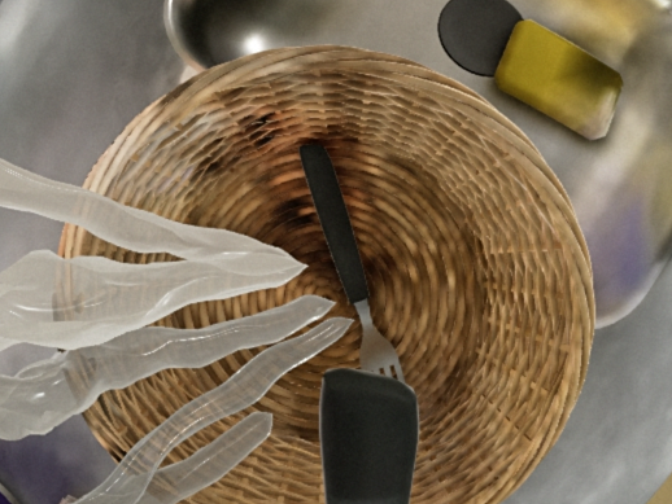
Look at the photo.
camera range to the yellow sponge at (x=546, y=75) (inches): 15.1
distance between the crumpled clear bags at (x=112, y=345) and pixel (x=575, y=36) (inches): 18.1
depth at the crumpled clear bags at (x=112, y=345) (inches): 7.9
